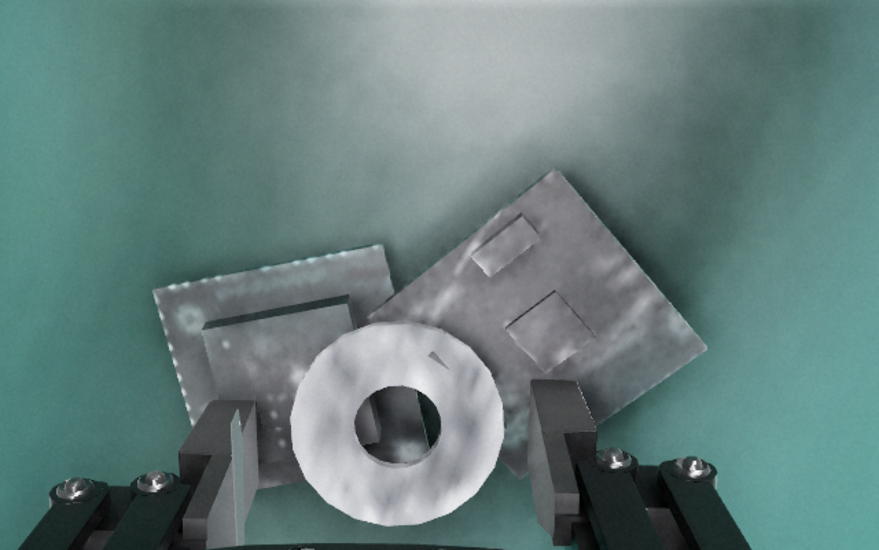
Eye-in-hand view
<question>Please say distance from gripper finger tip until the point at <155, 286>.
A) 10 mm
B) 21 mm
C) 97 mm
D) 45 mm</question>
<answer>D</answer>
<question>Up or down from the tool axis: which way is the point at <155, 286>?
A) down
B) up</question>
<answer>B</answer>
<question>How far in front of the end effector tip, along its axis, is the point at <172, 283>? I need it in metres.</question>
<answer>0.009 m</answer>
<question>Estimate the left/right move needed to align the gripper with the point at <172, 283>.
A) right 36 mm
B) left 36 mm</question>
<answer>B</answer>
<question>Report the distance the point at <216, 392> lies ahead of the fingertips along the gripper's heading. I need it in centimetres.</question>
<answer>0.8 cm</answer>
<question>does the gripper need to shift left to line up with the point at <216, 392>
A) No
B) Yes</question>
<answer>B</answer>
